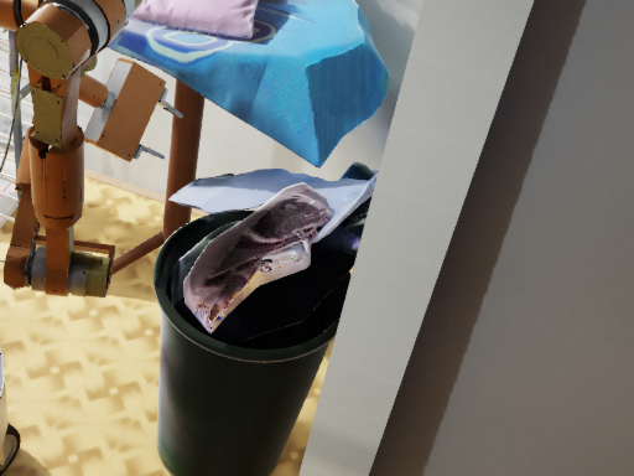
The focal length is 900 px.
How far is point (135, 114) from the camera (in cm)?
154.0
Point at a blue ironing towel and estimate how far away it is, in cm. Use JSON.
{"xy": [321, 72], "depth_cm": 177.0}
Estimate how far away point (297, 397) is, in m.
1.824
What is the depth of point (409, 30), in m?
2.149
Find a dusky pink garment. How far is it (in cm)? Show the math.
Pixel: (269, 242)
Opposite edges: (187, 305), (327, 204)
Size in the image = √((327 - 187)² + (305 - 204)²) = 173 px
Actual size ≈ 31.0 cm
Depth = focal length × actual size / size in the image = 900 × 31.0 / 173 = 161.3 cm
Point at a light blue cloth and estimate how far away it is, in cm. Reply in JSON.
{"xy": [193, 196], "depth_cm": 175.2}
